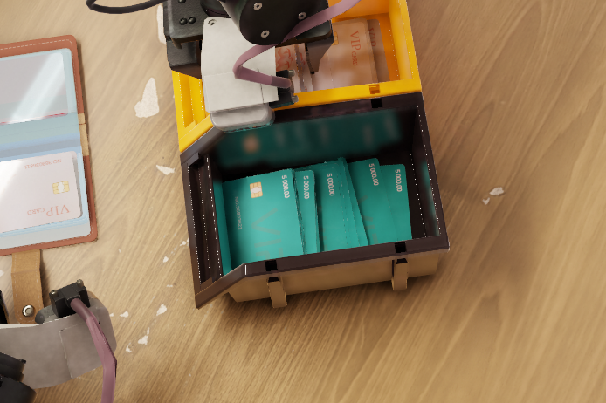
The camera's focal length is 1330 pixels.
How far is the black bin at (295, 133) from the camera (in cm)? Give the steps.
True size: about 18.4 cm
Edge pixels: (186, 221), (438, 185)
Size in pixels = sqrt((438 - 186)^2 + (221 - 185)^2) = 255 px
Depth = focal length * true size / size in pixels = 1330 * 18.4 / 255 = 96.0 cm
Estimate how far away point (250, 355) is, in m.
0.952
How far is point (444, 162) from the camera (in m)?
1.015
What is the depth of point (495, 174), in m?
1.013
